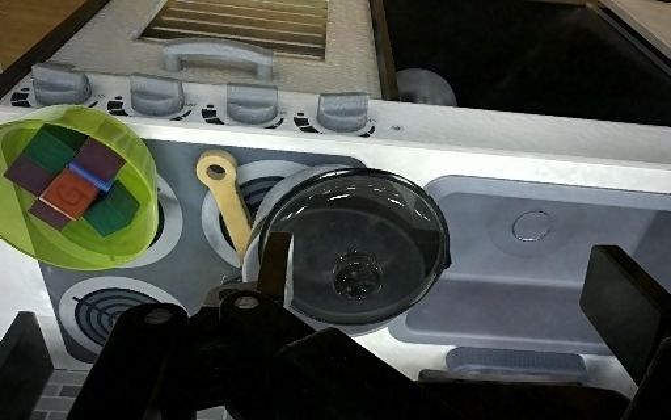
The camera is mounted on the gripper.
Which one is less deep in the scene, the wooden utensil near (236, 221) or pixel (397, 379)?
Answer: Pixel (397, 379)
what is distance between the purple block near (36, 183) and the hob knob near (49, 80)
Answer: 9.3cm
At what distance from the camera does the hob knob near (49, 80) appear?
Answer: 40.9cm
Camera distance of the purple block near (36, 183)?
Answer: 36.3cm
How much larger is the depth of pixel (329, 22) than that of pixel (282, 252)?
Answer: 47.3cm
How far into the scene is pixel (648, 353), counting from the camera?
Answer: 12.9cm
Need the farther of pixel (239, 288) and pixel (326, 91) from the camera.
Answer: Pixel (326, 91)
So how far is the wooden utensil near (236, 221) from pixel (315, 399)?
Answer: 31.8cm
